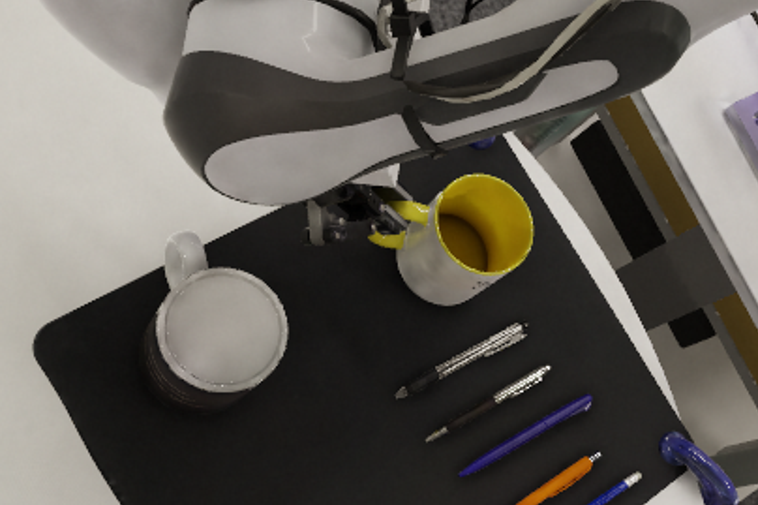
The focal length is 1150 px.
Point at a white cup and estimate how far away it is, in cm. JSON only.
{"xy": [449, 258], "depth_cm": 86.5}
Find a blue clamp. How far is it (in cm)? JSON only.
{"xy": [715, 496], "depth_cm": 102.1}
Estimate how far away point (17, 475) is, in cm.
79.3
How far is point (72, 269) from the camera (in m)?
0.845
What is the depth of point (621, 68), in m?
0.531
